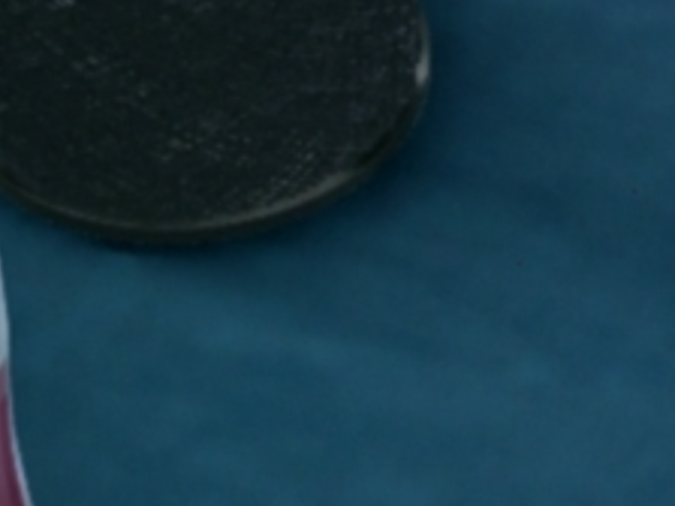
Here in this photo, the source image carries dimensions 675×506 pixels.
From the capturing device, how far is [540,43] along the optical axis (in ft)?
2.305

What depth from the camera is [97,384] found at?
0.649 m

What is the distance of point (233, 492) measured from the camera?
631mm

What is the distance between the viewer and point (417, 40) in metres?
0.694

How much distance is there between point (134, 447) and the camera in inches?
25.16

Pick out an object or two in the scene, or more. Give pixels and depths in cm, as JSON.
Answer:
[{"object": "black pen holder", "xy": [263, 128], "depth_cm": 65.8}]

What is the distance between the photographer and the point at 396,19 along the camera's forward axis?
67.0 centimetres

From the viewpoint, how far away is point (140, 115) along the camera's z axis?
65.2 centimetres

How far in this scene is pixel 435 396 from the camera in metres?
0.644
